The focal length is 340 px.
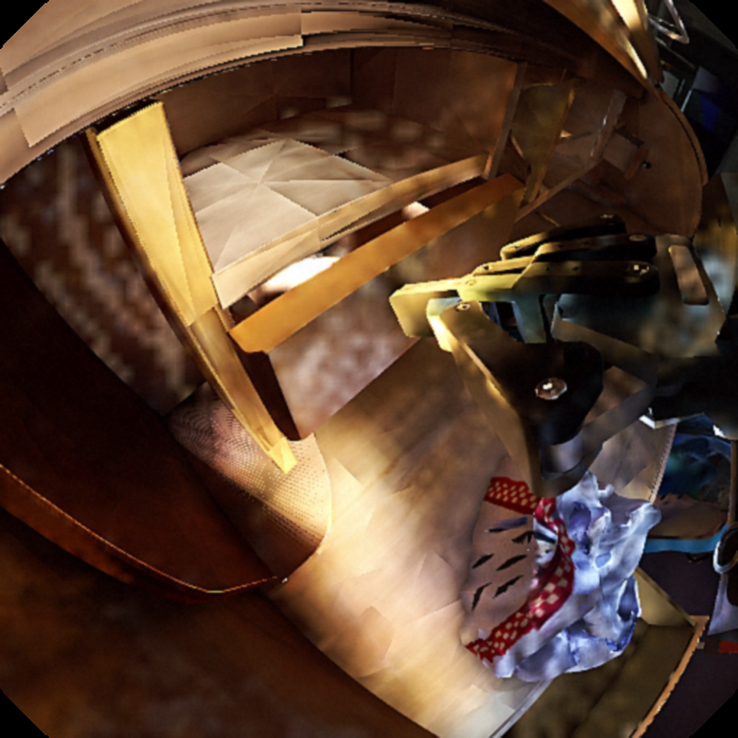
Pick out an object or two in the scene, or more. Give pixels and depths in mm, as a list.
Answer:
- white cloth [526,606]: 195 mm

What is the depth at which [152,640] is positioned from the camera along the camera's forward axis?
8.0 centimetres

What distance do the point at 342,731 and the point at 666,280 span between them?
0.260m

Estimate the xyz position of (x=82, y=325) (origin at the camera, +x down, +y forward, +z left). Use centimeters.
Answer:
(-3.3, 18.6, 21.3)

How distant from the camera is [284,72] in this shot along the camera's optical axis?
0.560 feet

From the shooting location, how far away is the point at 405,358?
0.395m

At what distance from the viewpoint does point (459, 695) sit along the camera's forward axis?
0.675ft

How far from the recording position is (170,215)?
0.077 metres

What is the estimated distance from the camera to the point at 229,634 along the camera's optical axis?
5.37 inches

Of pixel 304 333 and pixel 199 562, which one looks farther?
pixel 199 562

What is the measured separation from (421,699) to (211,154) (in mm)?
469

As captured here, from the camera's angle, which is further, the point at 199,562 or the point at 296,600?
the point at 296,600

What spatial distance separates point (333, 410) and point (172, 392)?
0.230 m

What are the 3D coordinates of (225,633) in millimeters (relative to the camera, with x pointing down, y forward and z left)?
(147, 134, 79)

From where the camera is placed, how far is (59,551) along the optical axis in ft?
0.233

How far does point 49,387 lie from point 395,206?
0.192 meters

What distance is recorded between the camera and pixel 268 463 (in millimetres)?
304
